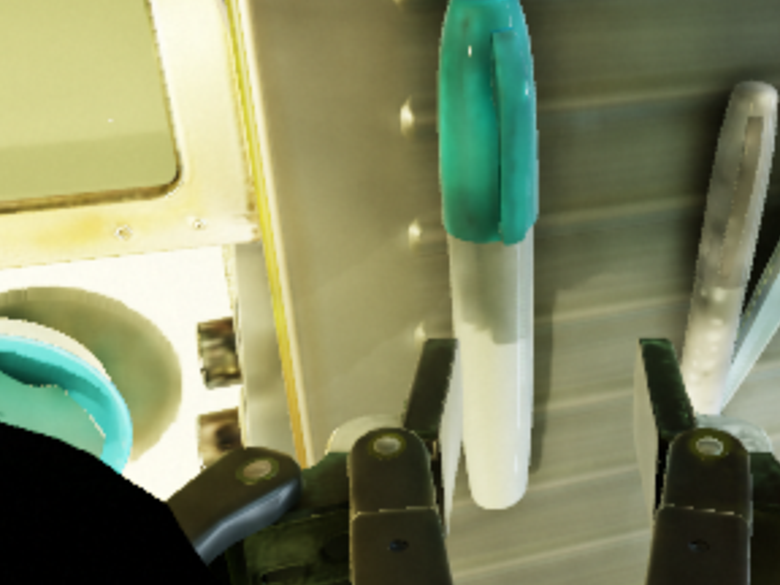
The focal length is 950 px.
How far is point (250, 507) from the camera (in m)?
0.133
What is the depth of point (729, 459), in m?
0.142
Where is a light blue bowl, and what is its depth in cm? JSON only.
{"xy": [12, 345], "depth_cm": 46.5}
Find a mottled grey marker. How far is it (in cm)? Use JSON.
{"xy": [738, 169], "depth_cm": 22.1}
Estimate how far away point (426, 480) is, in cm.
13.7
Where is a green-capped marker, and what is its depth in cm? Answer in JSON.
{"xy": [491, 280], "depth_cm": 20.8}
